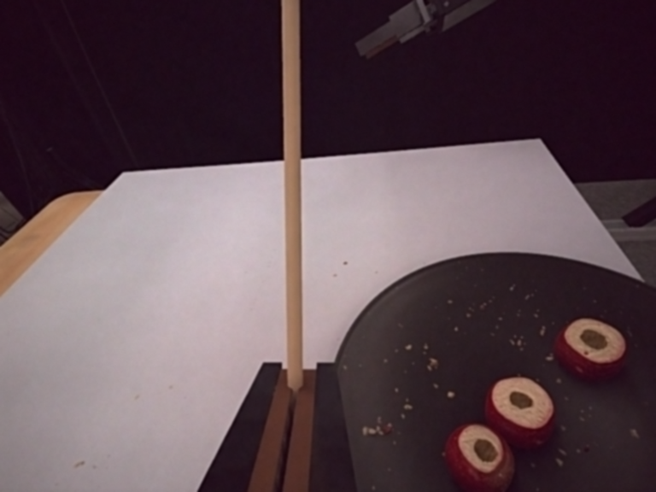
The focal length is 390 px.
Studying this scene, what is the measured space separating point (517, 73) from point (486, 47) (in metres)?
0.13

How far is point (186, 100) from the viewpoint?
1221 mm

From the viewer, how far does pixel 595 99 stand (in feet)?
3.98

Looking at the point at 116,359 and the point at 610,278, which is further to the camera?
the point at 116,359

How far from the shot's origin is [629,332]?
215 mm

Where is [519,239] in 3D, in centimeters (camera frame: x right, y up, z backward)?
(14.9, 0.5, -30.6)

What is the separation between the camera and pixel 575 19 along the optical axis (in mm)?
1068

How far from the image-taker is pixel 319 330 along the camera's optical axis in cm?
26.3

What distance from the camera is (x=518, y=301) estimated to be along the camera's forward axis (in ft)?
0.80

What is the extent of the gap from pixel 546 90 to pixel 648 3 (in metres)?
0.30

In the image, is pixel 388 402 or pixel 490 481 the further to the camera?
pixel 388 402

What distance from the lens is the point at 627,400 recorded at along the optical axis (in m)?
0.19

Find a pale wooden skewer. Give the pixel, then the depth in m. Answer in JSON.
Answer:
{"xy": [295, 328], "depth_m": 0.067}

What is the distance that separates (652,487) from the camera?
0.537 feet

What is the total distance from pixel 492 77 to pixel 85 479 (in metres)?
1.34

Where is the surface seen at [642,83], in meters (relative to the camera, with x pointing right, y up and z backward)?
(0.931, 0.482, -1.164)

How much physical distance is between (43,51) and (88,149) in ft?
1.11

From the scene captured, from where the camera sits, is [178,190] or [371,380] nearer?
[371,380]

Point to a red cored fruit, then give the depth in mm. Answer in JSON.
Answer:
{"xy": [509, 399], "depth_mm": 183}
